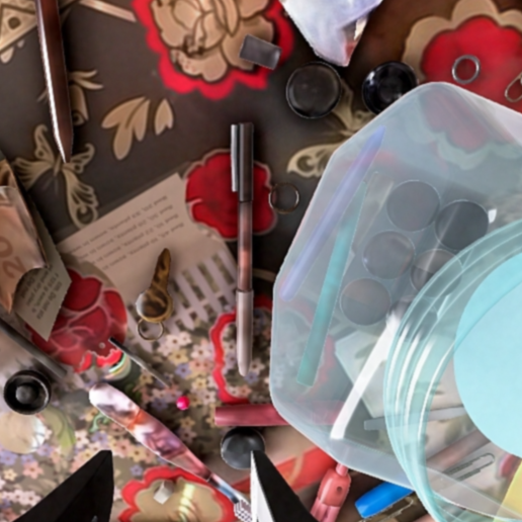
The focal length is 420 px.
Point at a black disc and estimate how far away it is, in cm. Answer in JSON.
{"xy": [231, 443], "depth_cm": 24.2}
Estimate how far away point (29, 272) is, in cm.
22.1
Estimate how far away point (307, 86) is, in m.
0.200
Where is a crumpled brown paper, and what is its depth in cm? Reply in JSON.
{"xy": [15, 242], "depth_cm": 21.3}
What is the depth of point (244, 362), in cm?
22.9
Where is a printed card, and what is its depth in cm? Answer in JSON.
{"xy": [38, 300], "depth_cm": 22.4}
